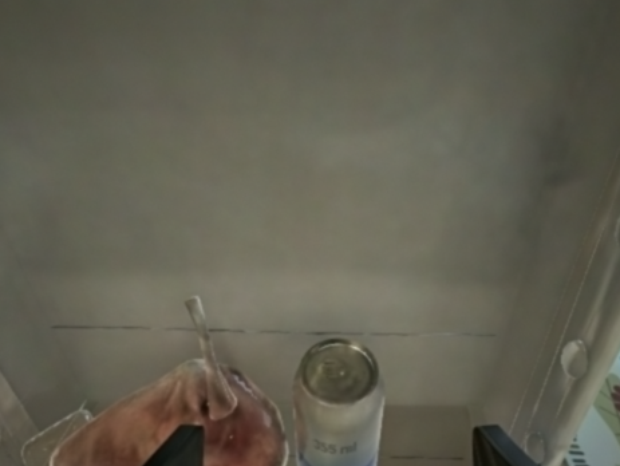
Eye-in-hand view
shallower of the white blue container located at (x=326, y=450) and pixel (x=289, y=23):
Pixel (x=289, y=23).
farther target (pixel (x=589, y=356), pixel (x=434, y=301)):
Pixel (x=434, y=301).
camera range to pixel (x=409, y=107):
22.8 cm.
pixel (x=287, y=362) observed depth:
35.5 cm.
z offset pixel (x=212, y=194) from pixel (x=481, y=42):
6.3 cm.
